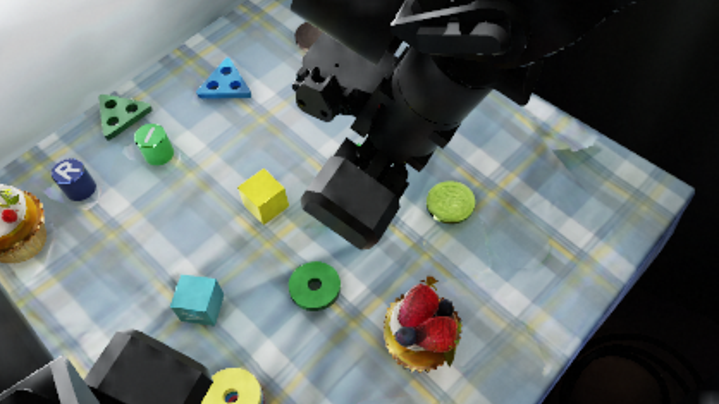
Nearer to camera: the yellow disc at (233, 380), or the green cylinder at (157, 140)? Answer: the yellow disc
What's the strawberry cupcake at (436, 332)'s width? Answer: approximately 0.059 m
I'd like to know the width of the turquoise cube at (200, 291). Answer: approximately 0.039 m
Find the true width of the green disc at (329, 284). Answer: approximately 0.043 m
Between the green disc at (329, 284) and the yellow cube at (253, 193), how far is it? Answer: approximately 0.105 m
